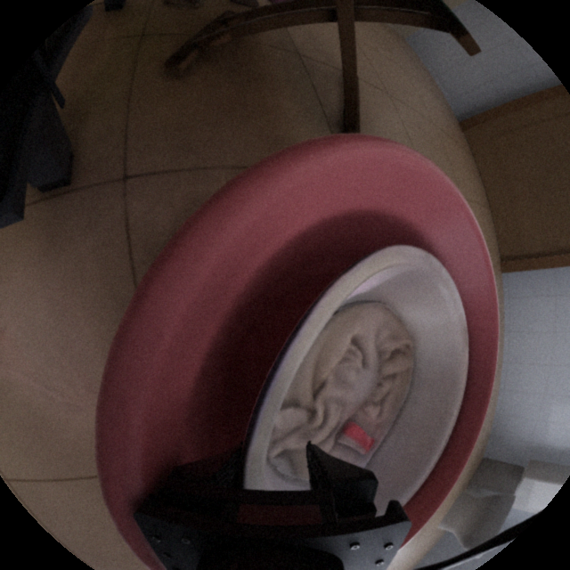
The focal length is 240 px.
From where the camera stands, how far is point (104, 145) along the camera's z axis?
0.172 meters

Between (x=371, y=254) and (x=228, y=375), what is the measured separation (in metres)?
0.178

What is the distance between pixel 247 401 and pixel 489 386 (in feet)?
1.280

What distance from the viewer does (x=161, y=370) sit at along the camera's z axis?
0.068m

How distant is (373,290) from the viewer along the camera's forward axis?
0.867 ft

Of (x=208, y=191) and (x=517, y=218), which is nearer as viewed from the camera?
(x=208, y=191)

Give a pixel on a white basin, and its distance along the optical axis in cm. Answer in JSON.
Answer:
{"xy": [409, 286], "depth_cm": 26.2}

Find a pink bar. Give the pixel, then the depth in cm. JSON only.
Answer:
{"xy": [354, 438], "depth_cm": 25.9}

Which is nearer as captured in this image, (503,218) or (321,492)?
(321,492)

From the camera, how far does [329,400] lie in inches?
9.71

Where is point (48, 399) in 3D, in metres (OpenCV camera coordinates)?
(-0.239, 0.115, 0.131)

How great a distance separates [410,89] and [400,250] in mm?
842

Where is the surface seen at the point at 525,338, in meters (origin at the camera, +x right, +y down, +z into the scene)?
(1.349, 0.302, 0.803)

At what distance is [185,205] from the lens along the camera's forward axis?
0.218 metres

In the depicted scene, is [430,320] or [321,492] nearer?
[321,492]

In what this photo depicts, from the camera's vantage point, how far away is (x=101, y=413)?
5.4 centimetres

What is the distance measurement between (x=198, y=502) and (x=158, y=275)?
0.089m

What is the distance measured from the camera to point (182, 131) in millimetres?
216

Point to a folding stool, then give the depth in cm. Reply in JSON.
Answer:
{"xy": [197, 43], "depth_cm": 19.4}

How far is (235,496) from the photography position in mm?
64
